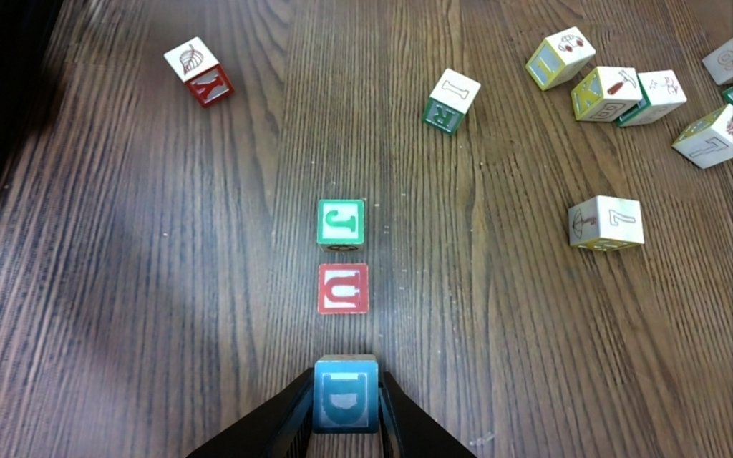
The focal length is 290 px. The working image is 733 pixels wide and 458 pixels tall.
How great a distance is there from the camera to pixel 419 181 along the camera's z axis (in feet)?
0.75

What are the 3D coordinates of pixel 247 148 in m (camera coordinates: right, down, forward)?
(-0.095, -0.064, 0.230)

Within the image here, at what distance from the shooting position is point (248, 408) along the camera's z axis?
18.3 centimetres

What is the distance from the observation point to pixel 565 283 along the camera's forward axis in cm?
21.2

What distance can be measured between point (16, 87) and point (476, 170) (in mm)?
370

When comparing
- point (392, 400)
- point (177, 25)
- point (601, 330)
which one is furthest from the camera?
point (177, 25)

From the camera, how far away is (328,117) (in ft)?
0.79

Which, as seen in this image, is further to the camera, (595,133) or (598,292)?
(595,133)

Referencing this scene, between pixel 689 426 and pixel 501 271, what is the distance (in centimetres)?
15.2

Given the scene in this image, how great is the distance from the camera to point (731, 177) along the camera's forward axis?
0.790 feet

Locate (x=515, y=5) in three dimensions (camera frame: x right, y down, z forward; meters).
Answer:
(0.145, -0.218, 0.281)

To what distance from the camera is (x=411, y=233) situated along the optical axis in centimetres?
21.7

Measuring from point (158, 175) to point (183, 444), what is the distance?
18.4 cm

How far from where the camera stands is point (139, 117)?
23.4 cm

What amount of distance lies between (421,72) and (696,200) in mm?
248

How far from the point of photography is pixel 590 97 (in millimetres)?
234

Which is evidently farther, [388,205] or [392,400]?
[388,205]
